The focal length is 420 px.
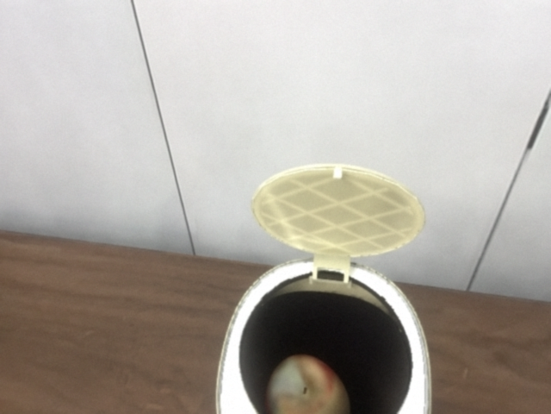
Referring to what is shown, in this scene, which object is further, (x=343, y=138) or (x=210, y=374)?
(x=343, y=138)

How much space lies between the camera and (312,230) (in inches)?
10.19

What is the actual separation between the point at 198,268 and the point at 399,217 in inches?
12.35

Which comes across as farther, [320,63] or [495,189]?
[495,189]

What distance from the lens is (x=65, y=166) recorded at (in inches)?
22.80

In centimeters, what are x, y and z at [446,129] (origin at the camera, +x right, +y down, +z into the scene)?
(17.1, -7.7, 41.5)

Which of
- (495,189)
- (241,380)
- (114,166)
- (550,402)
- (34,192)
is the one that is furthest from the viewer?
(34,192)

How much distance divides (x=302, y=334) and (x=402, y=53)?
0.864ft

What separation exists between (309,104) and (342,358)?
9.85 inches

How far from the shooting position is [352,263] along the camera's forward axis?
0.287 metres

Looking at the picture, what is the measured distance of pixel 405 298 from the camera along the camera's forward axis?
27.1 centimetres

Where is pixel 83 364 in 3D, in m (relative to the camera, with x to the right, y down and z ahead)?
(-0.188, 0.154, 0.406)

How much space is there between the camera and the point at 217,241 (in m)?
0.623

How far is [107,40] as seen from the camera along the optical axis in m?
0.445

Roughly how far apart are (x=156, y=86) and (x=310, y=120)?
7.06 inches

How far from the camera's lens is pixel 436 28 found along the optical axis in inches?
14.13

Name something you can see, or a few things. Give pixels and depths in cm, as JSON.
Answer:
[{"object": "cream colored bin", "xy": [306, 203], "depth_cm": 23.2}]

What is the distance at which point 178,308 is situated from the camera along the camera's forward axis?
1.480 feet
